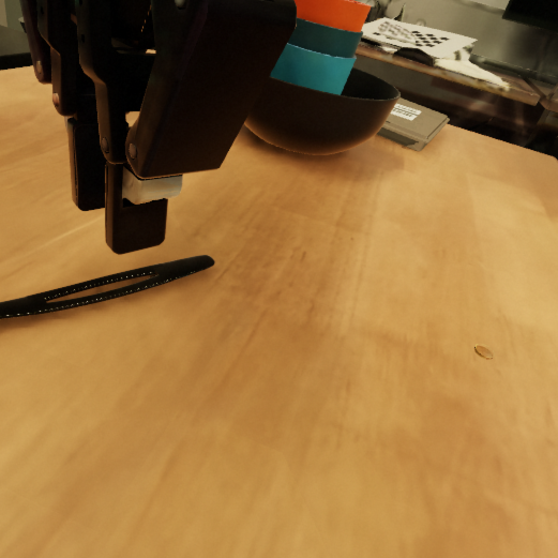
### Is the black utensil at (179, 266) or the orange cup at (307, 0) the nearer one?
The black utensil.

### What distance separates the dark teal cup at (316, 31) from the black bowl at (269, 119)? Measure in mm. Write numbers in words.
Seventy-nine millimetres.

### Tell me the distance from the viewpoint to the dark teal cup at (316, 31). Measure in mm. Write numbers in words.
Three hundred forty-four millimetres.

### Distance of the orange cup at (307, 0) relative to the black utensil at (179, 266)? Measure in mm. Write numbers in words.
Two hundred fifty-three millimetres.

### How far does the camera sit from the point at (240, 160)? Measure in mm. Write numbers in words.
Three hundred sixty-two millimetres.

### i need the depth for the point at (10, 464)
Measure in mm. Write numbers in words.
One hundred thirty-seven millimetres.

